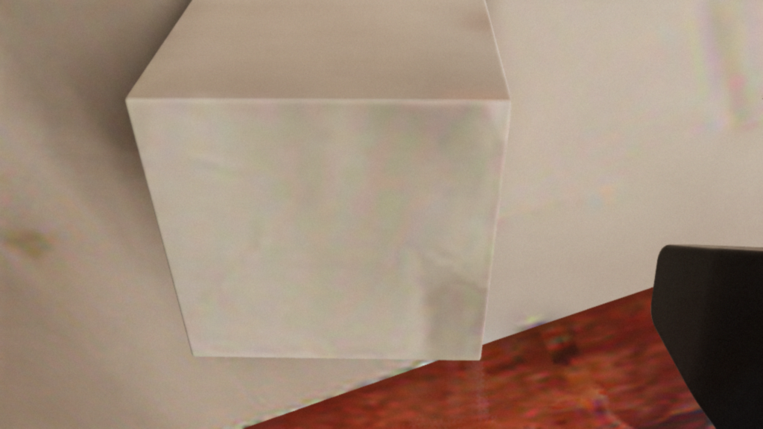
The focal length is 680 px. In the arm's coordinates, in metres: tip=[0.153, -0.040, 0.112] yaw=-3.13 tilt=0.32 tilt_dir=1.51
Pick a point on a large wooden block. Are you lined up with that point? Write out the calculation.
Large wooden block: pixel (305, 212)
Spot straight below the gripper: (339, 159)
Offset right in the picture ≈ -0.006 m
Offset up in the picture ≈ -0.010 m
Picture right, in the arm's axes = (cos(yaw), sin(yaw)) = (cos(-3.13), sin(-3.13)) = (-1.000, -0.012)
Picture up, in the arm's axes = (-sin(yaw), cos(yaw)) = (0.012, -1.000)
Move = offset right · picture right + offset up · picture up = -0.006 · (-1.000, -0.012) + (-0.010) · (0.012, -1.000) = (0.006, 0.010) m
New position = tip + move = (0.153, -0.040) + (0.006, 0.010) = (0.159, -0.030) m
Length of the move = √(0.006² + 0.010²) = 0.012 m
Lined up (within 0.02 m)? 0.012 < 0.02, so yes
